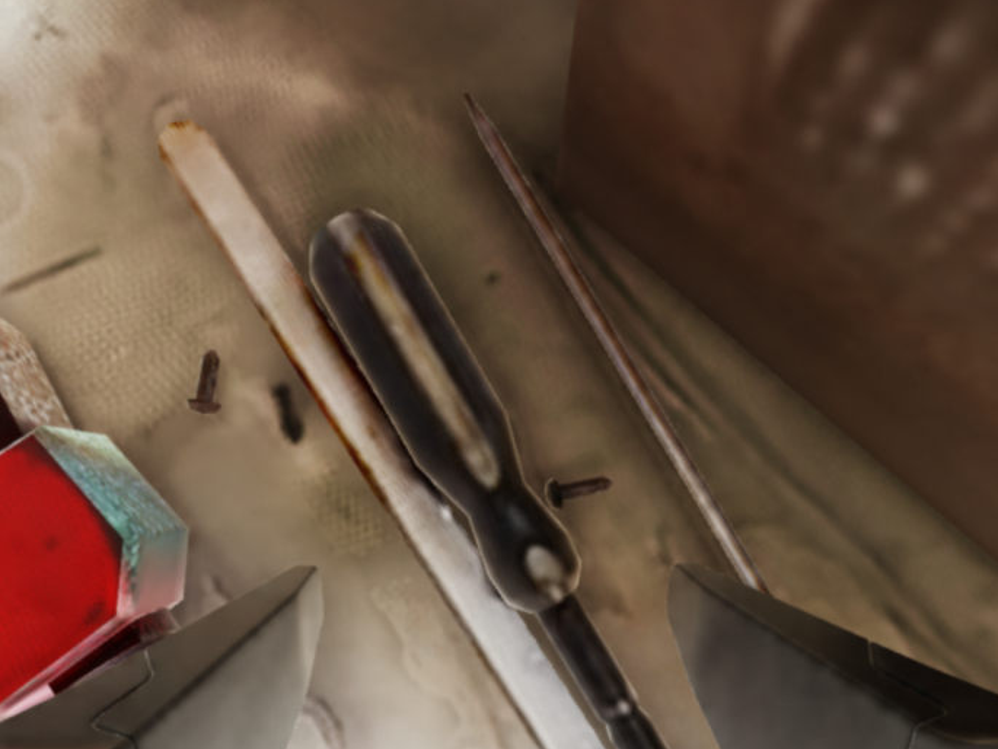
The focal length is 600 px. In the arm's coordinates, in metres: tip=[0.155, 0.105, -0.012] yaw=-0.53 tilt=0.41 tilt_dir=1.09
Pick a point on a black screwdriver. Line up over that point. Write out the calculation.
Black screwdriver: at (397, 343)
Where the gripper would land: (492, 581)
Error right in the image ~ -0.019 m
Error up in the image ~ 0.047 m
Image right, in the arm's axes = (cos(yaw), sin(yaw)) = (cos(-0.53), sin(-0.53)) = (0.863, -0.506)
Image up, in the arm's axes = (-sin(yaw), cos(yaw)) = (0.506, 0.863)
Move = error right * image right + error up * image up = -0.019 * (0.863, -0.506) + 0.047 * (0.506, 0.863) = (0.007, 0.050) m
Target = tip + move = (0.155, 0.105) + (0.007, 0.050) = (0.162, 0.155) m
Distance to move = sqrt(0.007**2 + 0.050**2) = 0.050 m
Lined up already (within 0.02 m)? 0.050 >= 0.02, so no
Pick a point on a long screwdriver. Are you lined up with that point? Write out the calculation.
Long screwdriver: at (531, 201)
Where the gripper would land: (492, 581)
Error right in the image ~ 0.008 m
Error up in the image ~ 0.081 m
Image right, in the arm's axes = (cos(yaw), sin(yaw)) = (cos(-0.53), sin(-0.53)) = (0.863, -0.506)
Image up, in the arm's axes = (-sin(yaw), cos(yaw)) = (0.506, 0.863)
Move = error right * image right + error up * image up = 0.008 * (0.863, -0.506) + 0.081 * (0.506, 0.863) = (0.048, 0.066) m
Target = tip + move = (0.155, 0.105) + (0.048, 0.066) = (0.203, 0.171) m
Distance to move = sqrt(0.048**2 + 0.066**2) = 0.082 m
Lined up (within 0.02 m)? 0.082 >= 0.02, so no
